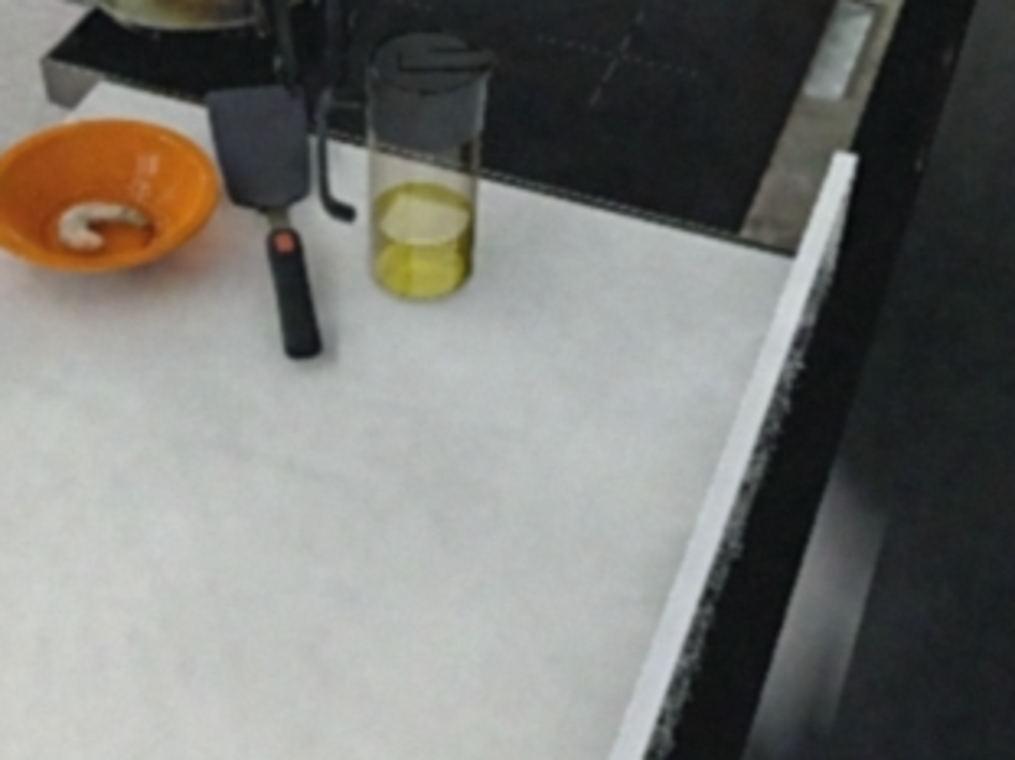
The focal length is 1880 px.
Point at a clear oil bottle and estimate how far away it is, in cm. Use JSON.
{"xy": [445, 184], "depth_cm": 124.4}
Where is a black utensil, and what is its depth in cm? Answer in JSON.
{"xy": [275, 122], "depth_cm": 143.2}
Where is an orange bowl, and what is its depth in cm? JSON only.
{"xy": [93, 154], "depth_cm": 139.8}
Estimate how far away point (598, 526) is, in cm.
115.8
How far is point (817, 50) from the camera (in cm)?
155.9
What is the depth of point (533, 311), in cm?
130.9
